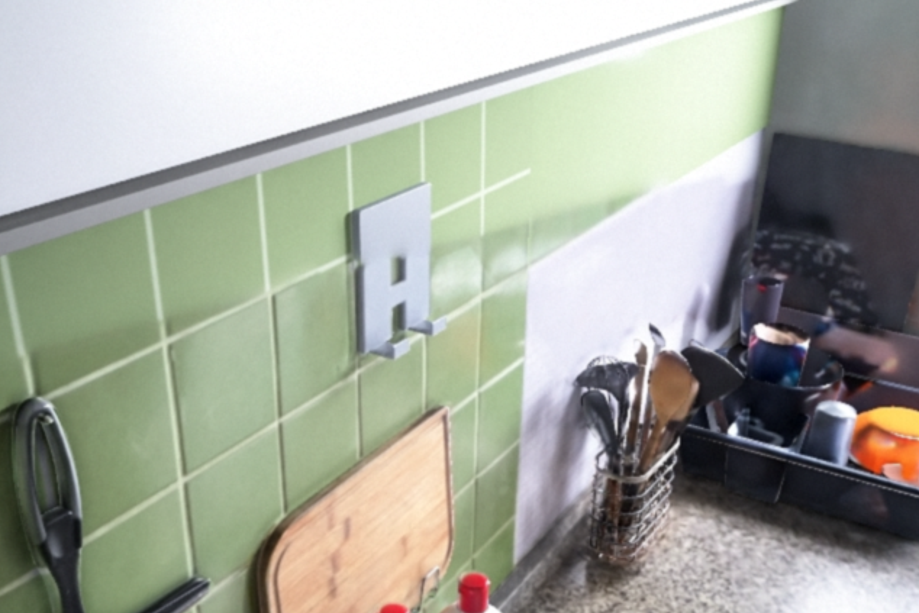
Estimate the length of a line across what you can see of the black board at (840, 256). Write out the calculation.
Actual size ≈ 29.2 cm
Opposite edges: (830, 317), (860, 146)
Apparent size = √((860 - 830)² + (317 - 146)²) = 174 px
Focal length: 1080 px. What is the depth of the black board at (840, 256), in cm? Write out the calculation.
Distance from the camera = focal length · actual size / apparent size = 1080 · 29.2 / 174 = 181.2 cm
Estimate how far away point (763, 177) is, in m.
1.898
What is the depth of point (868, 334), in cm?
185.0
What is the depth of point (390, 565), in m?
1.015
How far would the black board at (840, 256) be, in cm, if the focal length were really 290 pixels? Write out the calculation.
Distance from the camera = focal length · actual size / apparent size = 290 · 29.2 / 174 = 48.7 cm
